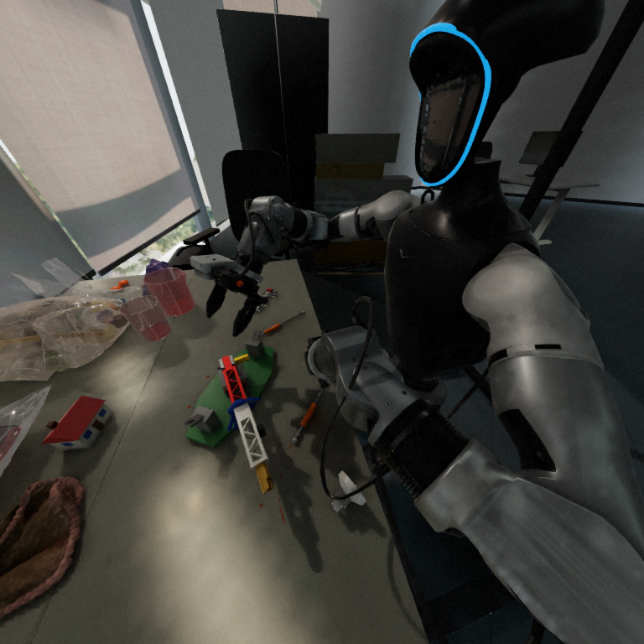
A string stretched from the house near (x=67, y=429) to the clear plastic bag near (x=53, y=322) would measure 24.6 centimeters.
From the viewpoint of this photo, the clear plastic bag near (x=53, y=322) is 44.9 centimeters away.
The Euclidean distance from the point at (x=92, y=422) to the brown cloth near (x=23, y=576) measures 18.1 centimeters.
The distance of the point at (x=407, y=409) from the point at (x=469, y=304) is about 13.0 centimeters.
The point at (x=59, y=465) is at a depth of 35.1 centimeters.
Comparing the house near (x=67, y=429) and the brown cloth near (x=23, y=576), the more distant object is the house.
